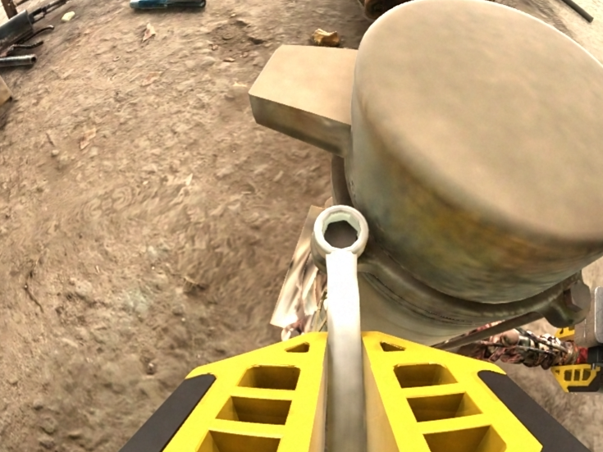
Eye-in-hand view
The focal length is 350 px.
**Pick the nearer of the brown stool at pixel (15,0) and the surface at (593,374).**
surface at (593,374)

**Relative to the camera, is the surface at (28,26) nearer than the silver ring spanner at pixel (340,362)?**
No

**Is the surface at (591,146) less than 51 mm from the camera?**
No

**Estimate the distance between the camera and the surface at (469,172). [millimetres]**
65

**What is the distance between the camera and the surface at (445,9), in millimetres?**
93

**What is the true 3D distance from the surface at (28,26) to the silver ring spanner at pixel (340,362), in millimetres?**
1081

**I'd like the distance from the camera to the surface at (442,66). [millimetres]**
79

